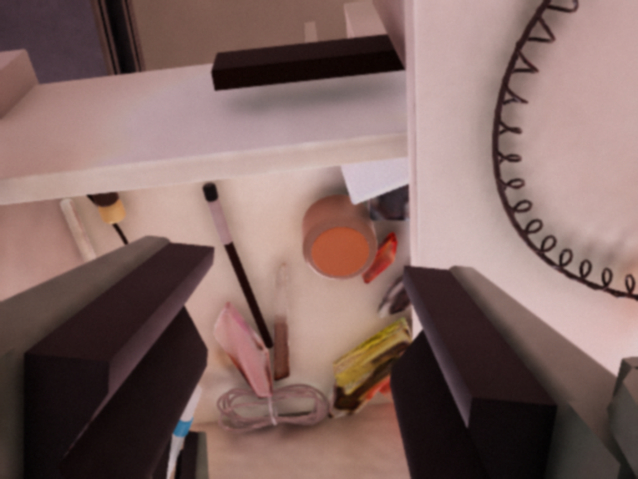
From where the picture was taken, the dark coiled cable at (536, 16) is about 15.4 centimetres away.
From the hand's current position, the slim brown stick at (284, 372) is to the left.
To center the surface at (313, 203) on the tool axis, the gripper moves 0.5 centimetres left and 1.5 centimetres down.
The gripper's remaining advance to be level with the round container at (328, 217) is 22.9 centimetres.
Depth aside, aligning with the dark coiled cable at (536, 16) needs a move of 5.7 centimetres right and 5.9 centimetres up.
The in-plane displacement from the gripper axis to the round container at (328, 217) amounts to 0.4 centimetres right and 1.9 centimetres down.
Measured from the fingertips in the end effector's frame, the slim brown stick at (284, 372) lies 2.7 centimetres left, 14.1 centimetres down and 30.3 centimetres forward.
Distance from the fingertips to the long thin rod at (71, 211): 28.0 centimetres.
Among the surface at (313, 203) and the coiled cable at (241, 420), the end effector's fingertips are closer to the surface at (313, 203).
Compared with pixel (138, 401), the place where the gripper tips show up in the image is higher.
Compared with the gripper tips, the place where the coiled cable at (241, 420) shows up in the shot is lower.
